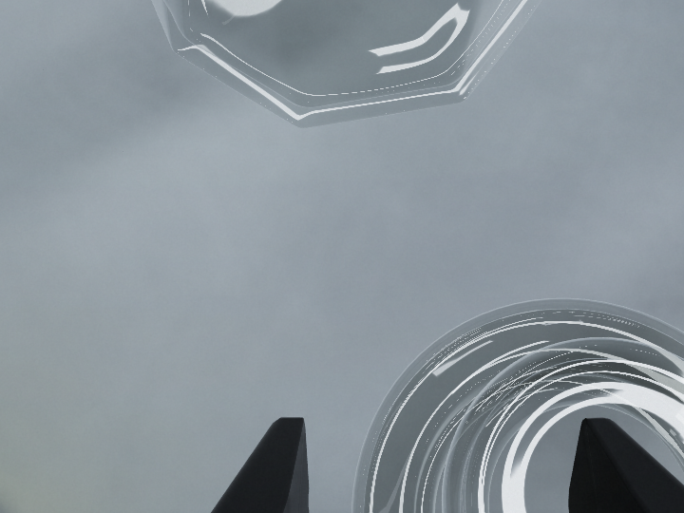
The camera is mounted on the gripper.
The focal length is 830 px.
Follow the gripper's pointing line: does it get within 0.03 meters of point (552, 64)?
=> No
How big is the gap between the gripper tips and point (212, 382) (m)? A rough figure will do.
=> 0.12
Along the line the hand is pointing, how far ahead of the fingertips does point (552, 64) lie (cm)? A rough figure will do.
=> 17
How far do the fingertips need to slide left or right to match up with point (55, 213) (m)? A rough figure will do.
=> left: 0.10
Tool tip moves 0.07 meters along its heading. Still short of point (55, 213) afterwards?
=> Yes
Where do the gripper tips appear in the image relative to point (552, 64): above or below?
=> Below
